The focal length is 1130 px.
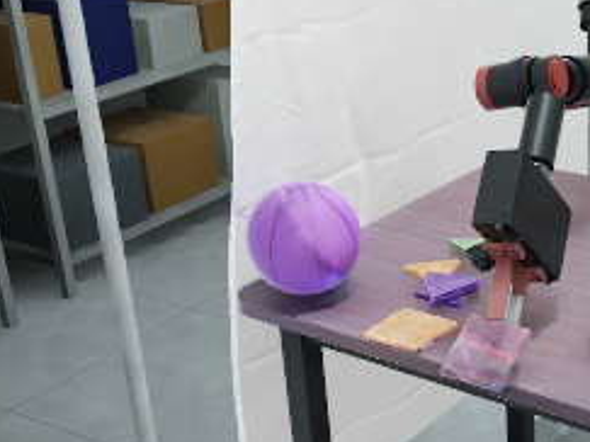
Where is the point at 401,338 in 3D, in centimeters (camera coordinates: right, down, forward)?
(11.5, 12.8, 121.7)

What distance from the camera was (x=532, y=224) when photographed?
3.801 feet

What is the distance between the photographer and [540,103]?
1224 millimetres

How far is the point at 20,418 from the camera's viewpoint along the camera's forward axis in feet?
8.756

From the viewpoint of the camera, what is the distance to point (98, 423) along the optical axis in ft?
8.560

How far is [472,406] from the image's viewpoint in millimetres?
2493

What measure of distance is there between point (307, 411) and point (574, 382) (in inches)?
16.16

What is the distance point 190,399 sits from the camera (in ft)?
8.748

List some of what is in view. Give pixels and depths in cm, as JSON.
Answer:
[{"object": "purple ball", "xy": [290, 248], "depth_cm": 128.7}, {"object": "pink square tile", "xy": [474, 353], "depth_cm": 114.6}]

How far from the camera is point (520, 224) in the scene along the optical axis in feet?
3.724

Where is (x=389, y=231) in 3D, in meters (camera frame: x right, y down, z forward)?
(0.128, 0.015, 1.528)

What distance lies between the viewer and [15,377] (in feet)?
9.392
